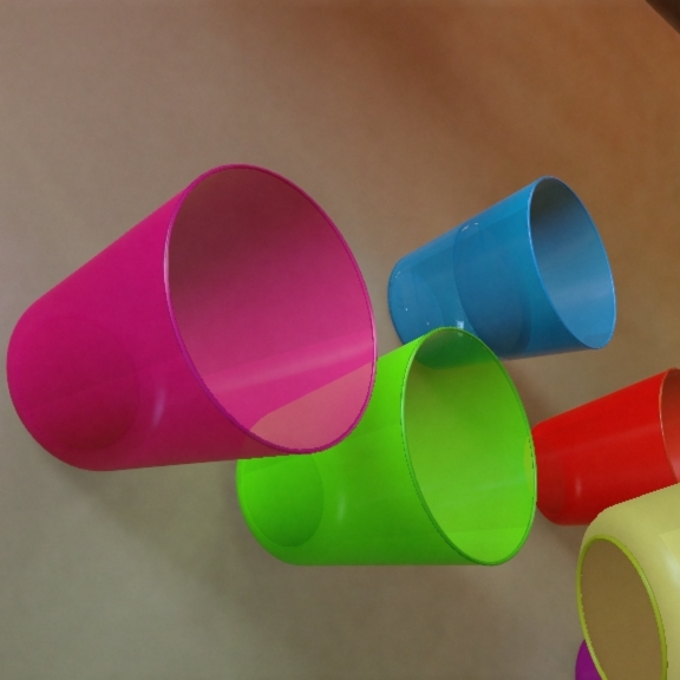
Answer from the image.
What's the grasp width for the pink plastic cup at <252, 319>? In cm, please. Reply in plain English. Close to 6.8 centimetres.
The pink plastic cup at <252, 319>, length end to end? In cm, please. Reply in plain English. I make the pink plastic cup at <252, 319> about 10.0 centimetres.
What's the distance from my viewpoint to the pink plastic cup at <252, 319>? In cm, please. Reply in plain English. Around 30.0 centimetres.
